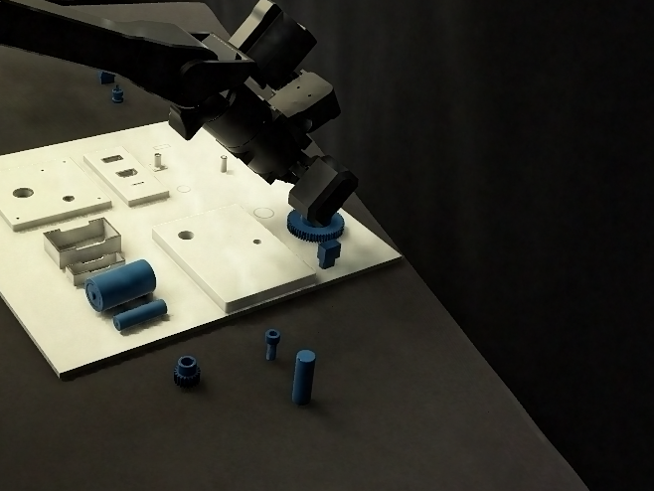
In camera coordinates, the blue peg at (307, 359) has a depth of 815 mm.
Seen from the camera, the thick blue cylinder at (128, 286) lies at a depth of 907 mm.
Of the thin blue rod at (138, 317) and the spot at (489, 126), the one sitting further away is the spot at (489, 126).
